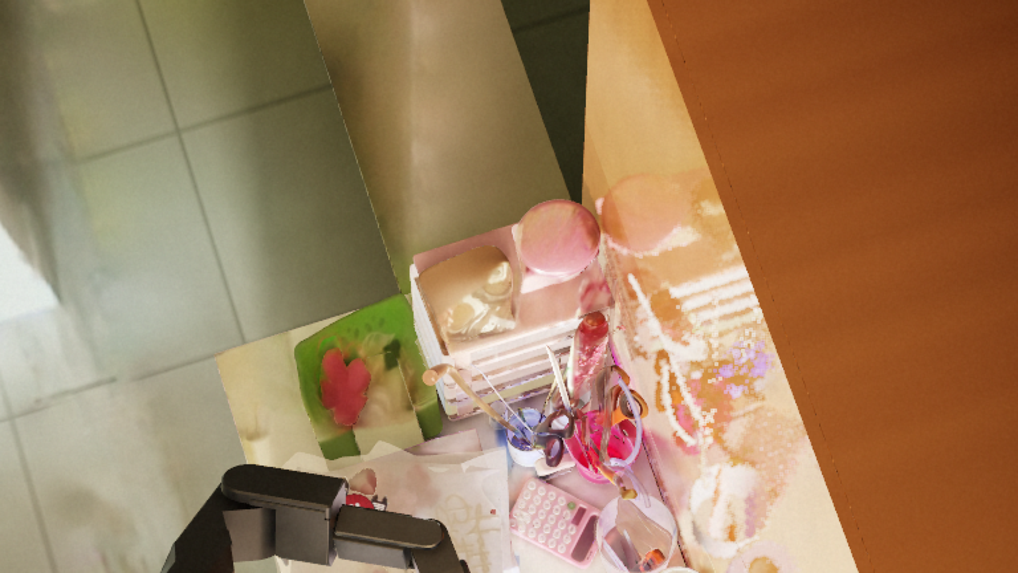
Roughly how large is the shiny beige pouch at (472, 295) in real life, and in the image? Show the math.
Physical size ≈ 12.1 cm
Endpoints: (430, 309), (512, 282)
Apparent size = √((512 - 430)² + (309 - 282)²) = 86 px
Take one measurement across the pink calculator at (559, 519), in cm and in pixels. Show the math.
Physical size ≈ 9.0 cm
Endpoints: (544, 548), (572, 495)
Apparent size = √((572 - 544)² + (548 - 495)²) = 60 px
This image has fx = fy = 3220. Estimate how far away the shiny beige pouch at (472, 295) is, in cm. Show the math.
Depth = focal length · physical size / apparent size = 3220 · 12.1 / 86 = 453.0 cm
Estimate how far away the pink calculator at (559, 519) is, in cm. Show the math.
Depth = focal length · physical size / apparent size = 3220 · 9.0 / 60 = 483.0 cm
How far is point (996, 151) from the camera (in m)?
3.51
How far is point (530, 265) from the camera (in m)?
4.50
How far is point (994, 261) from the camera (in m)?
3.47
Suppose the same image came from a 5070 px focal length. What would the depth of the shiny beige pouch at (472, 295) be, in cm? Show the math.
Depth = focal length · physical size / apparent size = 5070 · 12.1 / 86 = 713.3 cm
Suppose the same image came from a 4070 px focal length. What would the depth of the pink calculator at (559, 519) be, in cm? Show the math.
Depth = focal length · physical size / apparent size = 4070 · 9.0 / 60 = 610.5 cm
